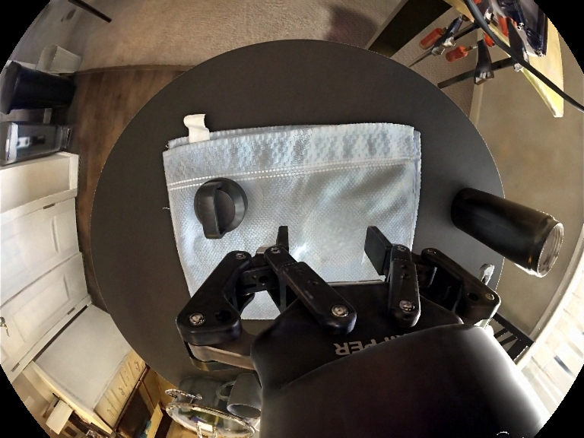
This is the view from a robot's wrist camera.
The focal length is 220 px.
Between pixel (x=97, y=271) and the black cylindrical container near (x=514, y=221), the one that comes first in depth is the black cylindrical container near (x=514, y=221).
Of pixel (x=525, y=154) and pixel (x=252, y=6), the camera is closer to pixel (x=525, y=154).
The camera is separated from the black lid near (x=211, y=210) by 257 mm.
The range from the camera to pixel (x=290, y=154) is 315 mm.
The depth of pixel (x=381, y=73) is 283 mm.
